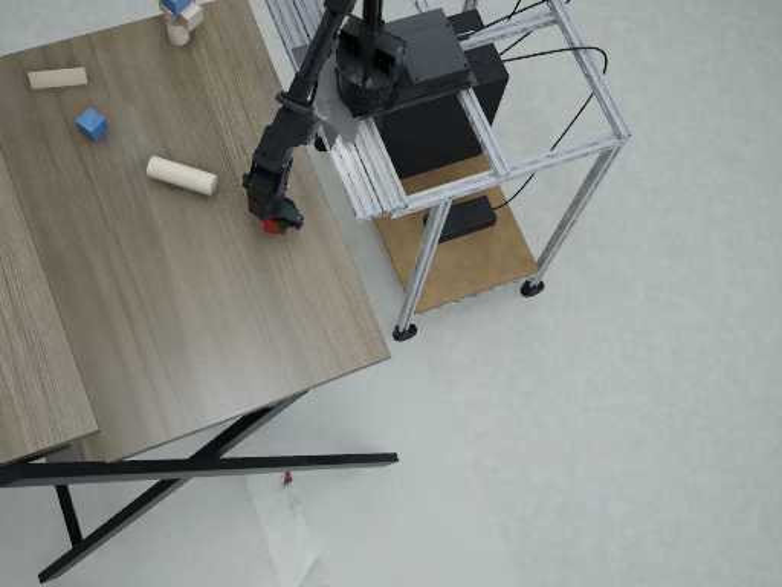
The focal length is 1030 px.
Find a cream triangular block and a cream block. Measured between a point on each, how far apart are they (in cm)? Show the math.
Cream triangular block: at (63, 77), depth ≈ 150.5 cm
Cream block: at (191, 16), depth ≈ 148.9 cm
Offset in the image plane ≈ 20.9 cm
Depth offset = 150.5 - 148.9 = 1.6 cm
Total distance = √(offset in the image plane² + depth offset²) = √(20.9² + 1.6²) = 21.0 cm
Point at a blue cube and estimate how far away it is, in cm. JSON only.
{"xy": [92, 118], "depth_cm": 146.6}
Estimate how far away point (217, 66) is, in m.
1.552
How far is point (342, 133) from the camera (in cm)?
152.8
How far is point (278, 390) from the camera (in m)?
1.380
